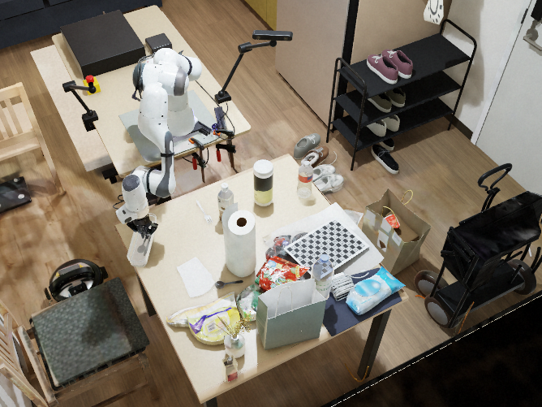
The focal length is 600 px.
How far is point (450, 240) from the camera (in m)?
2.541
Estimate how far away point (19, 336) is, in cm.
273.5
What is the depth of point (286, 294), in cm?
212.9
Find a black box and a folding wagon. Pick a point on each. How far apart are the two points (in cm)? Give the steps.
Black box: pixel (103, 53), depth ≈ 318.7 cm
Folding wagon: pixel (516, 218), depth ≈ 257.0 cm
Gap across the image ≈ 210.6 cm
Depth gap = 318.7 − 257.0 = 61.7 cm
Straight-line distance = √(gap across the image² + depth gap²) = √(210.6² + 61.7²) = 219.5 cm
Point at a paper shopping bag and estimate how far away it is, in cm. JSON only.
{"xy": [286, 310], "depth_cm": 222.1}
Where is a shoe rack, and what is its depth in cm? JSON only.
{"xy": [353, 102], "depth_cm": 364.6}
